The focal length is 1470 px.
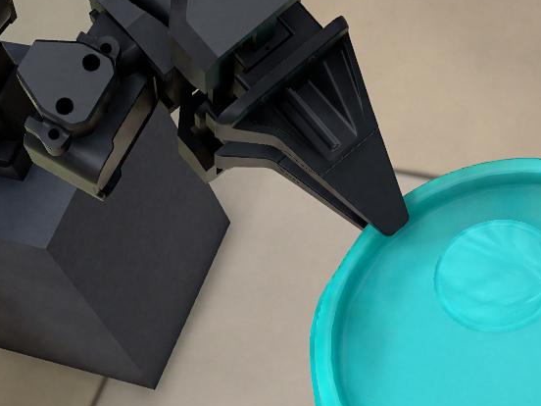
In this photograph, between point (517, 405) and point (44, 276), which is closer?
point (517, 405)

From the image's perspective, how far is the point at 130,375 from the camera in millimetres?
1013

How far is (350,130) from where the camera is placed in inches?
20.98

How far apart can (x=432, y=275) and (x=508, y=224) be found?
0.109ft

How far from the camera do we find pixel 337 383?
0.515m

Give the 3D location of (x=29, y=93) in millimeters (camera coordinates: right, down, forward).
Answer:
(-83, -38, 507)

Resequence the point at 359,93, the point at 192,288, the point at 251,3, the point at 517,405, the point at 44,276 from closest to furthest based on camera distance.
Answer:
1. the point at 251,3
2. the point at 517,405
3. the point at 359,93
4. the point at 44,276
5. the point at 192,288

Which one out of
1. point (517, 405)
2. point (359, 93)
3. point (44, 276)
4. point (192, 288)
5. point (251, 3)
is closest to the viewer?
point (251, 3)

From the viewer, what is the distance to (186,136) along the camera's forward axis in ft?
1.986

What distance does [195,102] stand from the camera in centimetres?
60.8

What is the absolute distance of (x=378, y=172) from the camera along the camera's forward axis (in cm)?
53.5

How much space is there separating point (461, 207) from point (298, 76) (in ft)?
0.256

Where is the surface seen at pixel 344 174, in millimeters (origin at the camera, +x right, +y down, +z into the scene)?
(27, -10, 532)

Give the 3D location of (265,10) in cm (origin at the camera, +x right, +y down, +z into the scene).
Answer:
(-0.2, -6.1, 46.2)

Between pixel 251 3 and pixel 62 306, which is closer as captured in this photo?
pixel 251 3

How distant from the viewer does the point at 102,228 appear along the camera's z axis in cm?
92.0

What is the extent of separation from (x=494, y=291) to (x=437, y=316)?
2.2cm

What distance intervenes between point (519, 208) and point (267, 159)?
9.8 centimetres

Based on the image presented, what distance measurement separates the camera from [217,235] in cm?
106.4

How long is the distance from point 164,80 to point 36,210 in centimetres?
35.0

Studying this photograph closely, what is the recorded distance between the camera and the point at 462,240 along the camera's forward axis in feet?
1.760

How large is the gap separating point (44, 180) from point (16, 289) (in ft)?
0.305

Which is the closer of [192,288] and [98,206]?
[98,206]
